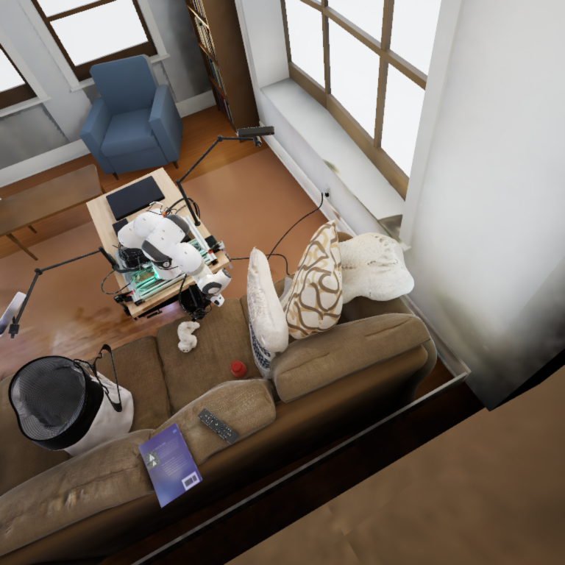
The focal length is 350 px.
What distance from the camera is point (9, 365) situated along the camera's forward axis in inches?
105.49

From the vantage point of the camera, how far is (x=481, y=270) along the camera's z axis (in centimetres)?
156.0

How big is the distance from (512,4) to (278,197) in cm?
248.2

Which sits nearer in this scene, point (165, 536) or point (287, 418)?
point (287, 418)

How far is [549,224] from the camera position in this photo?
1.16 meters

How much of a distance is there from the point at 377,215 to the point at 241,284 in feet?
3.92

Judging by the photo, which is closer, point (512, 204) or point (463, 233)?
point (512, 204)

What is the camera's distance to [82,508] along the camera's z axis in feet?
4.02

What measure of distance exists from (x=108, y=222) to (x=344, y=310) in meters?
1.68

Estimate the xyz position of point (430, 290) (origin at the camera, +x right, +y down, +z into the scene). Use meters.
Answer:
(0.872, 0.045, 2.038)

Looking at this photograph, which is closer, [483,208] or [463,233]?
[483,208]

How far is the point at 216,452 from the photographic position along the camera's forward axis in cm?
137.3

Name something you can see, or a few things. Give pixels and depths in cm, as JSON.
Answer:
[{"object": "white teddy bear", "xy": [188, 340], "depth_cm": 194.9}, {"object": "cream pillow", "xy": [273, 332], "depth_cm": 151.8}, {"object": "cream soft furnishing", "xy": [371, 265], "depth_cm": 177.4}, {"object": "dark gray remote control", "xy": [216, 422], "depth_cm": 134.1}, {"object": "black hanger", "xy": [119, 407], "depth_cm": 153.4}]

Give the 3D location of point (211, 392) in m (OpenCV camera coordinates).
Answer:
(-0.307, 0.476, 1.500)

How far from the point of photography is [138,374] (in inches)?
75.75

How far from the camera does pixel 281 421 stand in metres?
1.41

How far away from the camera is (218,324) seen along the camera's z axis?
2.05 metres

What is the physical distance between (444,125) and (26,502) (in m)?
2.13
